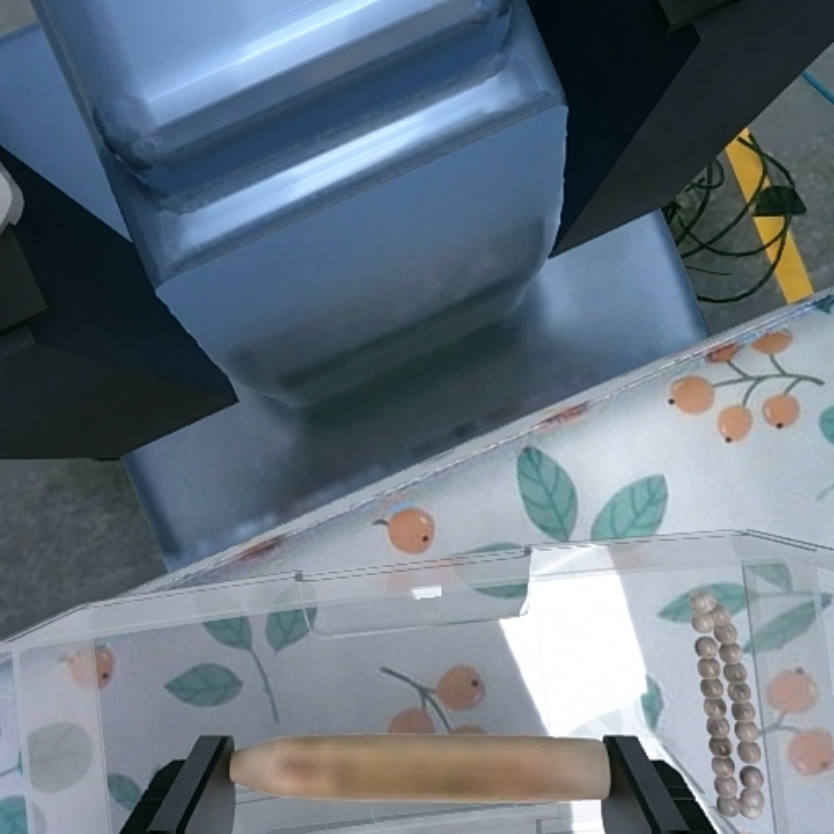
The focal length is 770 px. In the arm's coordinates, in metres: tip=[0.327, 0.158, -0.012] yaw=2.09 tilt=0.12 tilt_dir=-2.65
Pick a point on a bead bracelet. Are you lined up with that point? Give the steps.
Bead bracelet: at (724, 784)
Where the gripper would land: (417, 688)
Offset right in the image: about 0.090 m
Offset up in the image: about -0.026 m
Image right, in the arm's axes = (cos(yaw), sin(yaw)) = (cos(2.09), sin(2.09)) = (-0.496, 0.868)
Image up, in the arm's axes = (-sin(yaw), cos(yaw)) = (-0.868, -0.496)
Move = offset right * image right + offset up * image up = 0.090 * (-0.496, 0.868) + (-0.026) * (-0.868, -0.496) = (-0.022, 0.091) m
Target = tip + move = (0.327, 0.158) + (-0.022, 0.091) = (0.305, 0.249) m
Distance to move = sqrt((-0.022)^2 + 0.091^2) = 0.094 m
Lined up (within 0.02 m)? 0.094 >= 0.02, so no
